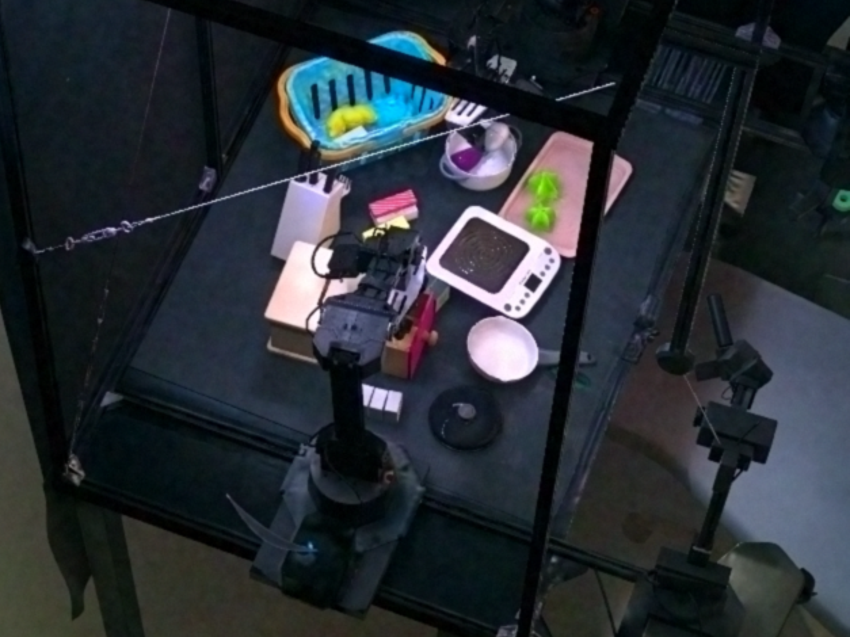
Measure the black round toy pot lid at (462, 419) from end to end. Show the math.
Actual span: about 11.7 cm
Endpoints: (428, 419), (504, 419)
Span in pixels = 504 - 428 = 76 px
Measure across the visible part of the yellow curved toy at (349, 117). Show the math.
Actual span: about 8.4 cm
Endpoints: (325, 128), (371, 109)
Span in pixels = sqrt((371 - 325)^2 + (128 - 109)^2) = 50 px
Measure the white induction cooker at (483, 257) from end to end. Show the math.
Actual span: about 18.4 cm
Endpoints: (444, 236), (544, 290)
Span in pixels = sqrt((544 - 444)^2 + (290 - 236)^2) = 114 px
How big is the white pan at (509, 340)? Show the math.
Actual span: about 11.5 cm
Endpoints: (471, 329), (531, 371)
Span in pixels = sqrt((531 - 471)^2 + (371 - 329)^2) = 73 px
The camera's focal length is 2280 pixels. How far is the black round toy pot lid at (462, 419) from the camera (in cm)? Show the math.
Depth = focal length * actual span / span in pixels = 2280 * 11.7 / 76 = 351.0 cm
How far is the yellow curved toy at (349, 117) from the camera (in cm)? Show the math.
Depth = focal length * actual span / span in pixels = 2280 * 8.4 / 50 = 383.0 cm
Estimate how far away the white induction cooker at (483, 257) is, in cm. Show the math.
Depth = focal length * actual span / span in pixels = 2280 * 18.4 / 114 = 368.0 cm
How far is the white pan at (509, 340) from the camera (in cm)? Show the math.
Depth = focal length * actual span / span in pixels = 2280 * 11.5 / 73 = 359.2 cm
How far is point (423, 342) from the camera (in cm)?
358.7
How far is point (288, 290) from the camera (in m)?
3.536
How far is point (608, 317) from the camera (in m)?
3.634
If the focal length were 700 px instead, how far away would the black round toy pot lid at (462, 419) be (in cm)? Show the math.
Depth = focal length * actual span / span in pixels = 700 * 11.7 / 76 = 107.8 cm
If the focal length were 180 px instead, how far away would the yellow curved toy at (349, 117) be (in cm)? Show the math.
Depth = focal length * actual span / span in pixels = 180 * 8.4 / 50 = 30.2 cm
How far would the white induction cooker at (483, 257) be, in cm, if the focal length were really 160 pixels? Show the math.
Depth = focal length * actual span / span in pixels = 160 * 18.4 / 114 = 25.8 cm
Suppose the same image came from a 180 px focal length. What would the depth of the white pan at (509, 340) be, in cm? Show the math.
Depth = focal length * actual span / span in pixels = 180 * 11.5 / 73 = 28.4 cm
